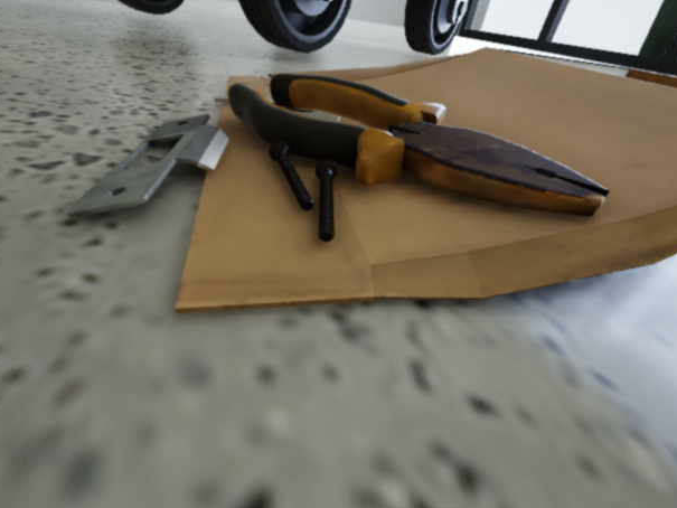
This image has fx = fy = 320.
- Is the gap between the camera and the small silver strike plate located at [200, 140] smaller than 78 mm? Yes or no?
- No.
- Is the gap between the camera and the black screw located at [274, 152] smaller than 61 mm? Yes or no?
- No.
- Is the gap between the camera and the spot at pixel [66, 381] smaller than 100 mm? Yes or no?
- Yes.
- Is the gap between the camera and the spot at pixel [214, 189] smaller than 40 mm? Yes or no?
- No.
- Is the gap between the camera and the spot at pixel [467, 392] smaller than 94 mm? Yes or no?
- Yes.
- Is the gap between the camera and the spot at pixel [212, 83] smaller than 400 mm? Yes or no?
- Yes.
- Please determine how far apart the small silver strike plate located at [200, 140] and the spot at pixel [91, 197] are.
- 41 mm.
